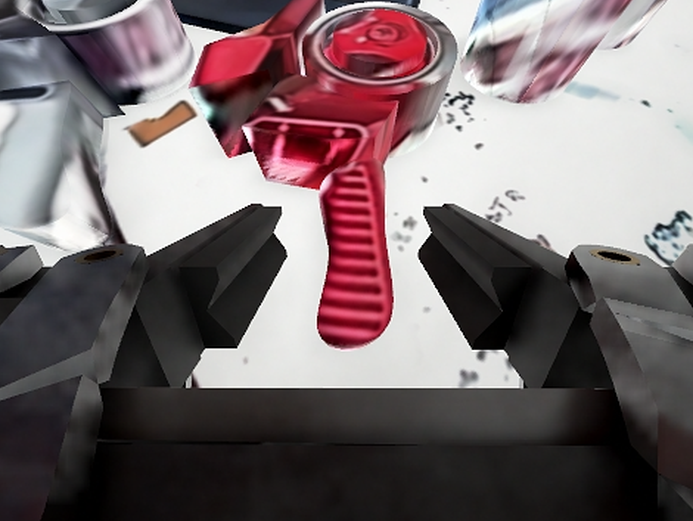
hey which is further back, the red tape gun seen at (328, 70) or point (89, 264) The red tape gun seen at (328, 70).
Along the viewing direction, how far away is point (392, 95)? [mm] 148 mm.
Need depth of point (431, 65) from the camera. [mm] 156 mm.
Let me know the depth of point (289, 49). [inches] 7 in.
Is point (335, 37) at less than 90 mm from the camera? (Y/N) N.
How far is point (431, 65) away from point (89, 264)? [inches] 8 in.
